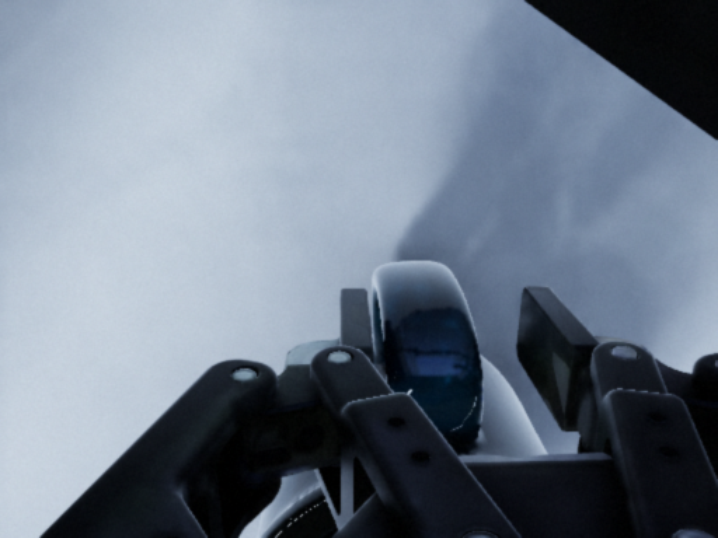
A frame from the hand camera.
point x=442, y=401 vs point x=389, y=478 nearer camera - Point x=389, y=478
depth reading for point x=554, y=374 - 14.6 cm
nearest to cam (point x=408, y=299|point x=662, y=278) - Point x=408, y=299
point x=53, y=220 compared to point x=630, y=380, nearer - Point x=630, y=380
